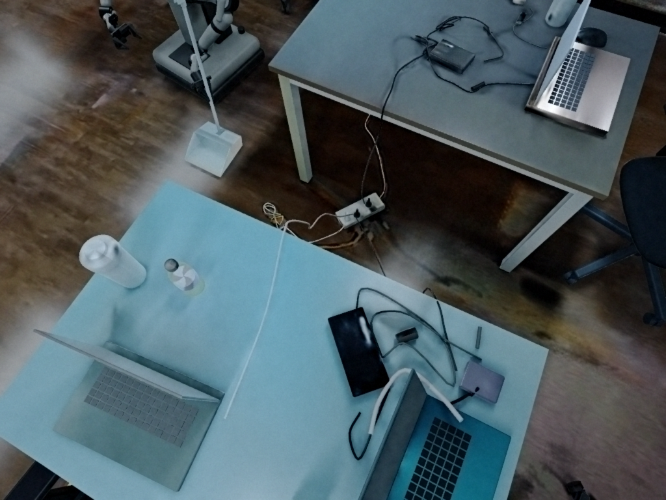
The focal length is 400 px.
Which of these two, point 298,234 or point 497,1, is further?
point 298,234

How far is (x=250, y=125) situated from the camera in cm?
233.9

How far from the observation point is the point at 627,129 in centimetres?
130.3

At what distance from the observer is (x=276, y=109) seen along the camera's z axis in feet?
7.822

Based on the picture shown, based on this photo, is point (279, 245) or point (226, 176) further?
point (226, 176)

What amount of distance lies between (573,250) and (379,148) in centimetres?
113.1

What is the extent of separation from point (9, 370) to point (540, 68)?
2.555 m

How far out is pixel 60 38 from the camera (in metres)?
2.676

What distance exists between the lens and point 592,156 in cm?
126.6

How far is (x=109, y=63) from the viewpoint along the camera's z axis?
257.2 cm

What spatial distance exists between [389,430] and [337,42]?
4.433 feet

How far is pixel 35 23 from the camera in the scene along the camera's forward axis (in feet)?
8.997

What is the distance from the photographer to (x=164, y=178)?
2.211 m

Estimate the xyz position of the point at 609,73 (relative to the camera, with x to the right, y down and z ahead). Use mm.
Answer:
(946, -605, 1362)

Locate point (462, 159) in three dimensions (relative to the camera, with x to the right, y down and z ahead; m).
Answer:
(0.716, -0.500, 2.205)

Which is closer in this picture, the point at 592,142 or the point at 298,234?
the point at 592,142

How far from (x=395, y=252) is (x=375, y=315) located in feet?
3.114
